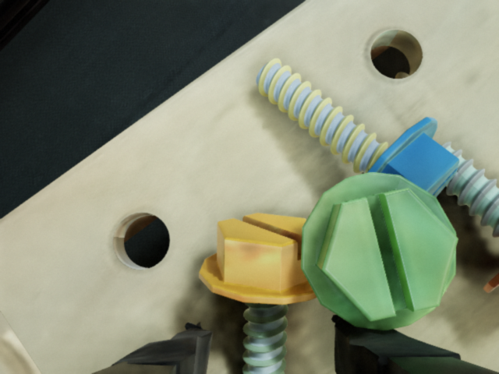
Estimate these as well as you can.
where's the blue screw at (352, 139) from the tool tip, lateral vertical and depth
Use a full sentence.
Relative to the jaws and in their own frame, the blue screw at (352, 139) is 0.021m right, 0.044m up and 0.018m forward.
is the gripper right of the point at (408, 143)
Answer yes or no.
No
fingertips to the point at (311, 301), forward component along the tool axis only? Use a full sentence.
Along the tool axis, the point at (311, 301) sits beyond the tool tip by 0.017m.
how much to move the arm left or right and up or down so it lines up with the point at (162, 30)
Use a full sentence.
To line the gripper up with the point at (162, 30), it should move 0.056m left and 0.070m up.
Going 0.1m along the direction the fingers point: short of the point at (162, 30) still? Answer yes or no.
Yes
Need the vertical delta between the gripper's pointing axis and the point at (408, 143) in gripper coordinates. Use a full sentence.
Viewed through the wrist-mounted camera, the point at (408, 143) is displaced vertically from the gripper's boresight by 0.045m up.
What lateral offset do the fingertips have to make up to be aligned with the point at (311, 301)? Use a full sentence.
The arm's lateral step to align the jaws with the point at (311, 301) is 0.012m right.
